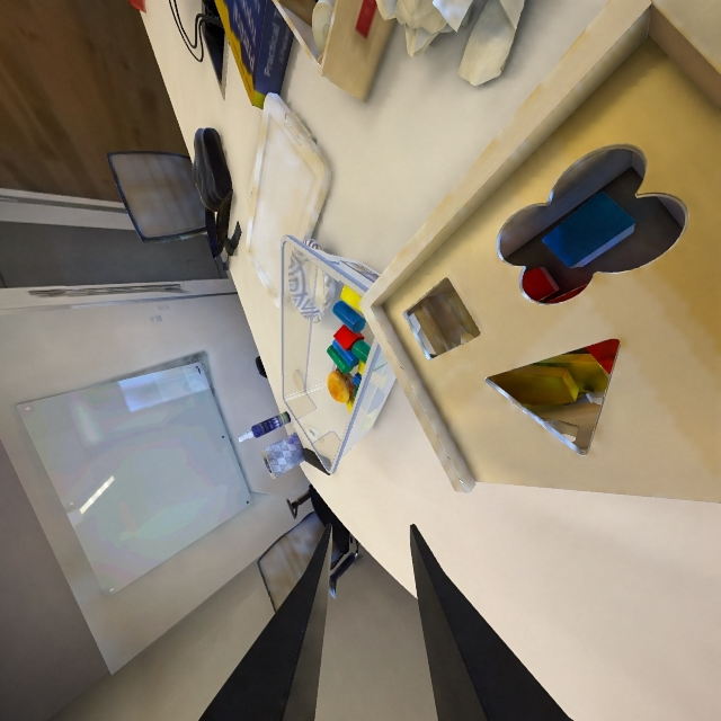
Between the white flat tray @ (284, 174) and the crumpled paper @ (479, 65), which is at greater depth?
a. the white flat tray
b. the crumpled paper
a
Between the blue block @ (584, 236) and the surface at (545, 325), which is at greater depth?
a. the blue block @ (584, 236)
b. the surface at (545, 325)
a
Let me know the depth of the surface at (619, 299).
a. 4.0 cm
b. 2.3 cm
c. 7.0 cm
c
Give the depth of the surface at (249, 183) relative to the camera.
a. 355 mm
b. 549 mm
b
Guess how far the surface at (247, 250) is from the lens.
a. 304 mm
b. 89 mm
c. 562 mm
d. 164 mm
c
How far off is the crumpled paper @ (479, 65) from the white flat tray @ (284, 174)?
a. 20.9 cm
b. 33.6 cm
b
